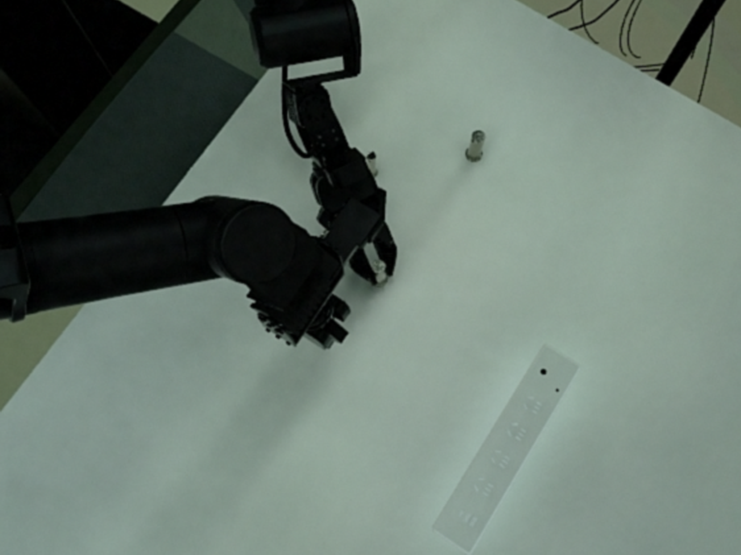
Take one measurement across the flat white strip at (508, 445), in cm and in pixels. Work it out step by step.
Real size ≈ 29.1 cm
Endpoints: (450, 542), (563, 354)
Apparent size = √((563 − 450)² + (542 − 354)²) = 219 px
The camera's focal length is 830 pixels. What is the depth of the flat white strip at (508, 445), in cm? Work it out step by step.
Distance from the camera = focal length × real size ÷ apparent size = 830 × 29.1 ÷ 219 = 110.3 cm
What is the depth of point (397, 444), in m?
1.10
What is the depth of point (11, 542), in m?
1.04
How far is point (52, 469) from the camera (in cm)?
107.0
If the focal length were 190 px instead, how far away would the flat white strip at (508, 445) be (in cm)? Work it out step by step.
Distance from the camera = focal length × real size ÷ apparent size = 190 × 29.1 ÷ 219 = 25.2 cm
